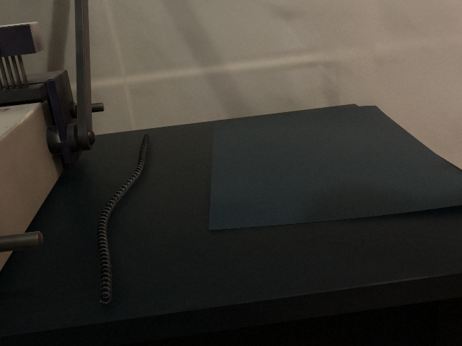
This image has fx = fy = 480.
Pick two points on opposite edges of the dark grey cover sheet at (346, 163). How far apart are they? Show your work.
Physical size ≈ 21.2 cm
Opposite edges: (211, 177), (436, 154)
Size in pixels = √((436 - 211)² + (177 - 154)²) = 226 px
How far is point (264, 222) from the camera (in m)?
0.37
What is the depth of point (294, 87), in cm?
66.7
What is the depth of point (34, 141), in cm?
42.3
